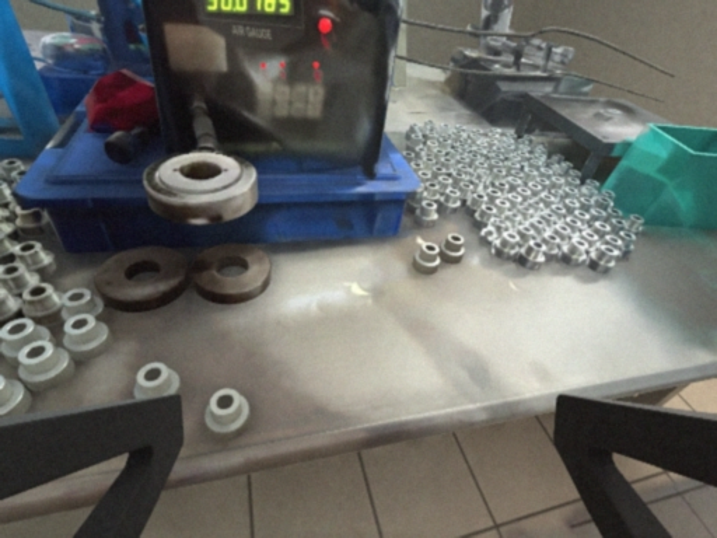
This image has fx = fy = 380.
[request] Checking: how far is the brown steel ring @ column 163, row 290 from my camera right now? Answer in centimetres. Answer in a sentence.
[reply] Seen from the camera, the brown steel ring @ column 163, row 290 lies at a depth of 32.8 cm.
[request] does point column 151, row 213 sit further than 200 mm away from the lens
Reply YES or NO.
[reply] YES.
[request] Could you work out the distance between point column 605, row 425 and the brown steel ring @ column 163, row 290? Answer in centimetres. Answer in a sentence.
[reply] The distance separating point column 605, row 425 and the brown steel ring @ column 163, row 290 is roughly 33.4 cm.
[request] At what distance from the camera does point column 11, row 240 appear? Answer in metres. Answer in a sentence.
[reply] The camera is separated from point column 11, row 240 by 0.353 m.
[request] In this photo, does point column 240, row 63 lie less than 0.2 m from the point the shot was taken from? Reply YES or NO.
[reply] NO.
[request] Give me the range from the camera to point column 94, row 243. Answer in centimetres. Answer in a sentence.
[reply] The camera sees point column 94, row 243 at a depth of 36.5 cm.
